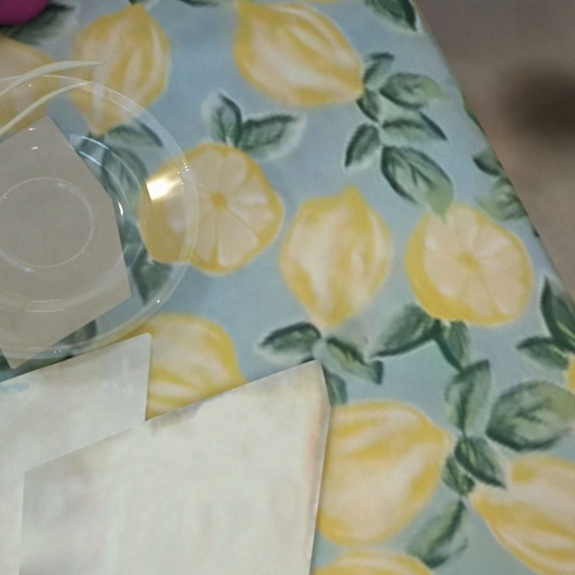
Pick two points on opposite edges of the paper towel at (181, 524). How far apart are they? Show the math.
Actual span ≈ 15.3 cm
Edges: (21, 536), (316, 515)
Span in pixels = √((316 − 21)² + (536 − 515)²) = 296 px
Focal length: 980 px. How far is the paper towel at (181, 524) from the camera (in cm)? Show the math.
Distance = focal length × actual span / span in pixels = 980 × 15.3 / 296 = 50.7 cm
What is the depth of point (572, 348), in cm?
56.4
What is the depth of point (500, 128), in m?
1.492
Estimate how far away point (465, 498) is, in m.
0.532
